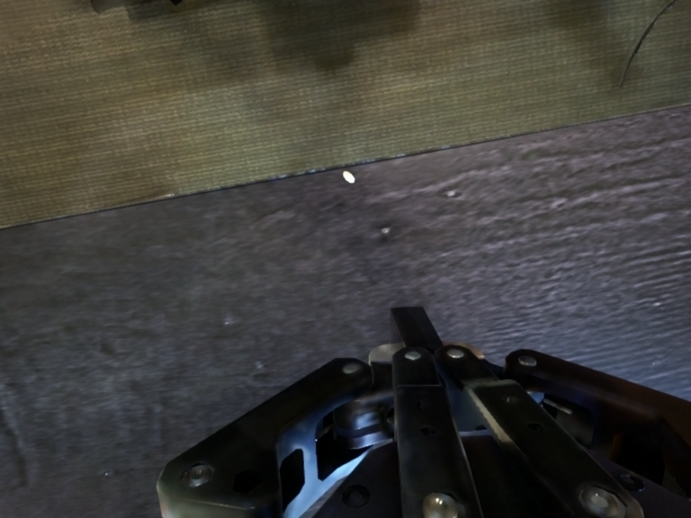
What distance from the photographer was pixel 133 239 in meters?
0.183

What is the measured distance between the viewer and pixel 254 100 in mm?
850

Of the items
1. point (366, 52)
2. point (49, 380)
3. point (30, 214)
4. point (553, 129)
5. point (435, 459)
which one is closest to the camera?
point (435, 459)

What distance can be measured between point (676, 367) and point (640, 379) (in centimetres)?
1.8

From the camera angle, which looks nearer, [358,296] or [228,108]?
[358,296]

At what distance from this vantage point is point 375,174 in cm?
18.0

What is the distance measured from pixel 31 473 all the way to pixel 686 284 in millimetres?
323

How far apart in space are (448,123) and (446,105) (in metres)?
0.035

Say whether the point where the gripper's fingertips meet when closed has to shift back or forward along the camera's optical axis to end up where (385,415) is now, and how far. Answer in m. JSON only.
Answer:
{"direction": "back", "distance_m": 0.052}

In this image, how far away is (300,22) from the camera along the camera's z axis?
2.681 ft

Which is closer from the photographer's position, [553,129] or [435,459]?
[435,459]

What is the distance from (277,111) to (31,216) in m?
0.552

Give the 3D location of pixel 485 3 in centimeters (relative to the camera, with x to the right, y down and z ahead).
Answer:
(26.5, -48.5, 82.0)

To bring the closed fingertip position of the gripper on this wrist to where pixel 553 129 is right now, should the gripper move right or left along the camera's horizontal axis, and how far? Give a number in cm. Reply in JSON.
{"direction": "right", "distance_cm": 6.2}

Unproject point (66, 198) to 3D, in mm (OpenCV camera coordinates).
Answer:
(-571, -124, 886)

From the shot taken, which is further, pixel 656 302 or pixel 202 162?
pixel 202 162

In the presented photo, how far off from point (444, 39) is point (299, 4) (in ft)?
0.932

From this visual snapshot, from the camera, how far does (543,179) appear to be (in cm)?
18.3

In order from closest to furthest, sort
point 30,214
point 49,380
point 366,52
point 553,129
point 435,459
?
1. point 435,459
2. point 553,129
3. point 49,380
4. point 366,52
5. point 30,214

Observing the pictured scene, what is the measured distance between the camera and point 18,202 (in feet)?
2.901

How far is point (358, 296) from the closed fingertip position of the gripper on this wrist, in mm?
31

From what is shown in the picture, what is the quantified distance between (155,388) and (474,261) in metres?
0.157

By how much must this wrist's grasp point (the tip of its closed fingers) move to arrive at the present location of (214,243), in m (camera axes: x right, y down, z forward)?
(-0.079, -0.035, 0.015)

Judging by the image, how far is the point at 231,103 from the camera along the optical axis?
0.850 meters

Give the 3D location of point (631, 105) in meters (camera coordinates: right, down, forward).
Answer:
(0.580, -0.311, 0.879)

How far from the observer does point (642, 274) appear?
19.6 centimetres

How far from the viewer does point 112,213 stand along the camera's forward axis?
18.0 cm
